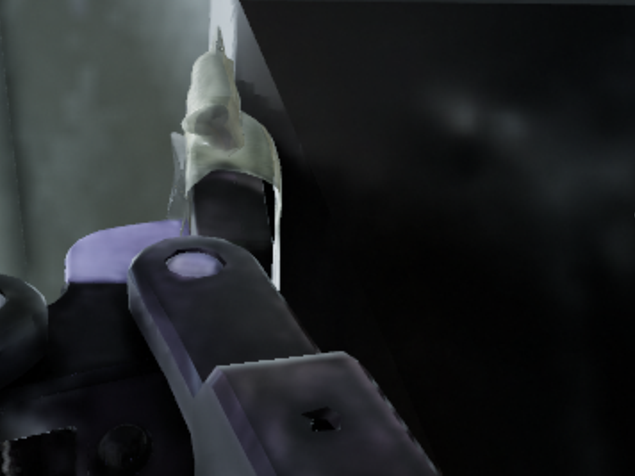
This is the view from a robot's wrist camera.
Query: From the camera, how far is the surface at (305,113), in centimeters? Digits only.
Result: 15.5
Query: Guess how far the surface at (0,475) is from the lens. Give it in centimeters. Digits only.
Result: 12.1
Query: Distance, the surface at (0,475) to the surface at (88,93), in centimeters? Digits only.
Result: 27.7
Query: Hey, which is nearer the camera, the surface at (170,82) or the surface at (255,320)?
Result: surface at (255,320)
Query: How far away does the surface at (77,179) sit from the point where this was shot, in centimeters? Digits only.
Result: 40.8
